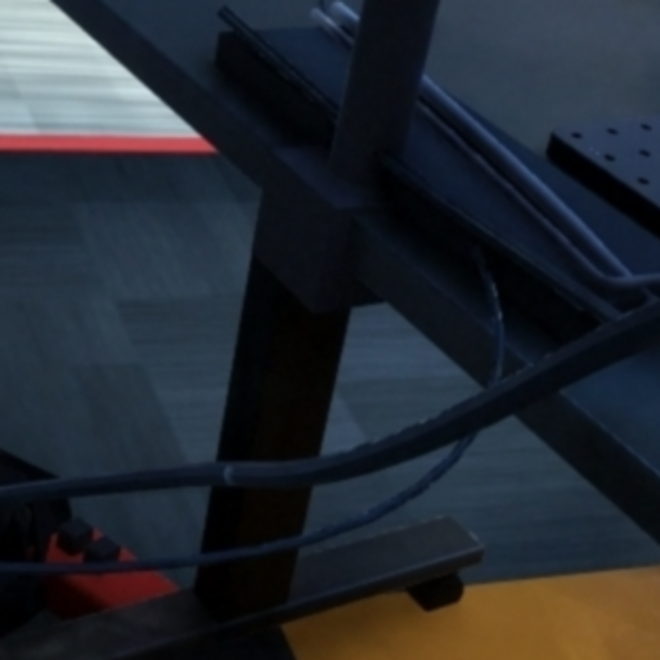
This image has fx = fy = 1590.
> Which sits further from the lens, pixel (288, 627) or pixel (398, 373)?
Pixel (398, 373)
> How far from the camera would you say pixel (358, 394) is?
6.5 feet
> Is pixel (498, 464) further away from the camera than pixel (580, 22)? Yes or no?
Yes
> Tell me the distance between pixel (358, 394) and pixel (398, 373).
0.3 feet
